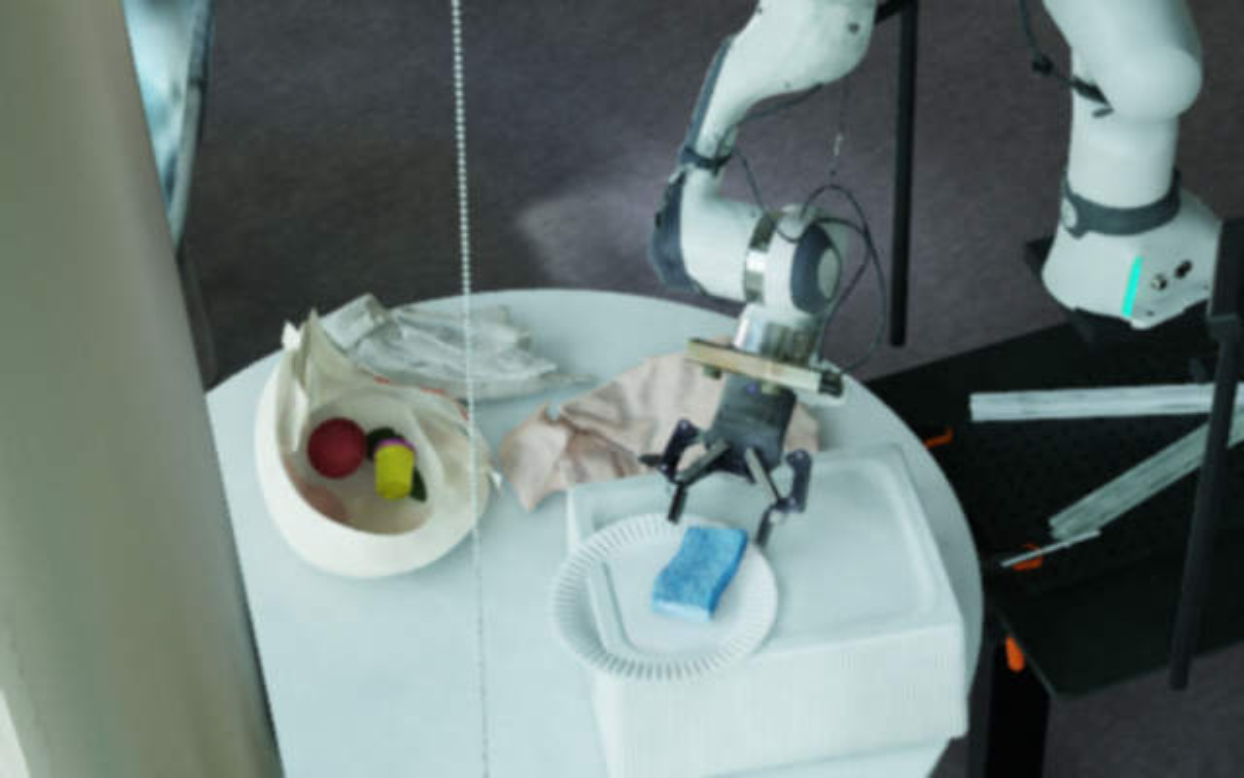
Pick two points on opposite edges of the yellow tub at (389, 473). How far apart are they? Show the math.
Actual size ≈ 6.8 cm
Edges: (395, 439), (395, 499)
Size in the image = 499 - 439 = 60 px
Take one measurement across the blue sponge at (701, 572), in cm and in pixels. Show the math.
Actual size ≈ 5.9 cm
Edges: (674, 558), (726, 585)
Size in the image = √((726 - 674)² + (585 - 558)²) = 59 px
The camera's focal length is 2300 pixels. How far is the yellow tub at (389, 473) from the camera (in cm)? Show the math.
Depth = focal length · actual size / size in the image = 2300 · 6.8 / 60 = 260.7 cm
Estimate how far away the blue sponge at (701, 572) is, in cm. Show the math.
Depth = focal length · actual size / size in the image = 2300 · 5.9 / 59 = 230.0 cm
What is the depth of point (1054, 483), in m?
2.75
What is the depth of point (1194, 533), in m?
2.39
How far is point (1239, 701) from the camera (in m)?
3.31
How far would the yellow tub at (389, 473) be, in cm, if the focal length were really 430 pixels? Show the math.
Depth = focal length · actual size / size in the image = 430 · 6.8 / 60 = 48.7 cm
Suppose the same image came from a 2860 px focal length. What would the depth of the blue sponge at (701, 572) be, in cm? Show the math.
Depth = focal length · actual size / size in the image = 2860 · 5.9 / 59 = 286.0 cm
